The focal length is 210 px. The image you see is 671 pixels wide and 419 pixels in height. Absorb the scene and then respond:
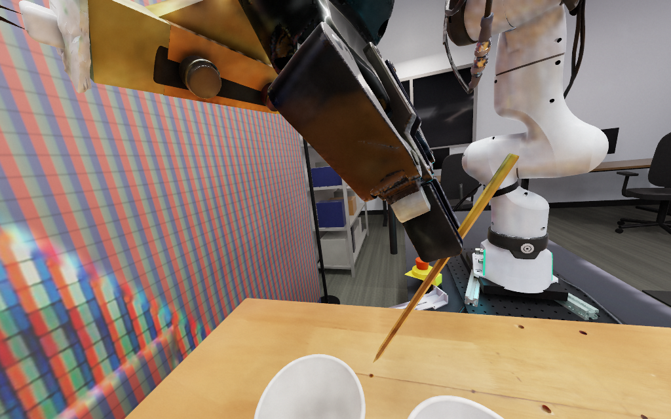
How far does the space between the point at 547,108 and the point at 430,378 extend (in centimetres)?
54.4

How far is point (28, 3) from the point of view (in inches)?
3.21

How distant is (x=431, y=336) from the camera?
344 millimetres

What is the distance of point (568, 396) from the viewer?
0.803 ft

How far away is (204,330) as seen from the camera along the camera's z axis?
0.661 metres

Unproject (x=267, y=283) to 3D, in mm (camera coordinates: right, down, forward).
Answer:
(-324, 355, 991)

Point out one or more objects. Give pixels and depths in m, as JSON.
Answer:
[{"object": "yellow pencil", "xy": [487, 192], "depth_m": 0.095}]

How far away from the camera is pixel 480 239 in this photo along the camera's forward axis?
0.966 meters

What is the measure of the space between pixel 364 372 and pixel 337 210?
1763 mm

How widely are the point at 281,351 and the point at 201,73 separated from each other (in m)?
0.391

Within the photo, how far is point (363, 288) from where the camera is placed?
76.10 inches

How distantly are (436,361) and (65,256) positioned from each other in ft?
2.183

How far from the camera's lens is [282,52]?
10.2 centimetres

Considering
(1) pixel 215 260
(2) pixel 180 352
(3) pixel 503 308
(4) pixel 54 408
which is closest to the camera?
(4) pixel 54 408

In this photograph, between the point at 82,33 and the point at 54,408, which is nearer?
the point at 82,33

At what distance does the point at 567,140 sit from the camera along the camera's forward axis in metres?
0.417

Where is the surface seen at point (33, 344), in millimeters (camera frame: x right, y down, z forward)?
(-504, 225, 346)

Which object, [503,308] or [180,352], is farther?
[180,352]
